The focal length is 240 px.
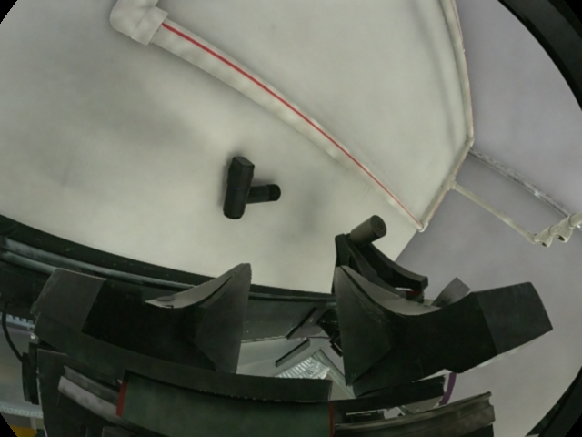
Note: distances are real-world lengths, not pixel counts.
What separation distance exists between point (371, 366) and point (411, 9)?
44.6 cm

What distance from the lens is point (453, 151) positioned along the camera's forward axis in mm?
643

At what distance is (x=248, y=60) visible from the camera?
18.6 cm

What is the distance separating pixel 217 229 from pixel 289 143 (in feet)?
0.428

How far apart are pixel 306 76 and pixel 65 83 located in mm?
231

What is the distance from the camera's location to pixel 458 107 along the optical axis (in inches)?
20.22

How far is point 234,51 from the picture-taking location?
0.173m

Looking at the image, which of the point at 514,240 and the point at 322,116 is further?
the point at 514,240

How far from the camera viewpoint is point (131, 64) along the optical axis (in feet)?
0.427

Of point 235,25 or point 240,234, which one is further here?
point 240,234

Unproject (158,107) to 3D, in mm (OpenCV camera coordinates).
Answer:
(-110, -92, 165)

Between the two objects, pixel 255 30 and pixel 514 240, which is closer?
pixel 255 30

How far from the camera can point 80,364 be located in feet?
0.360

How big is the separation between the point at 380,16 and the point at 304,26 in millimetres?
134

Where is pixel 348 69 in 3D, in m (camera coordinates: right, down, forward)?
(0.071, -0.184, 0.254)

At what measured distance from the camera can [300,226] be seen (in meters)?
0.363

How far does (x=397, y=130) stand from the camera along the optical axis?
38.5 cm
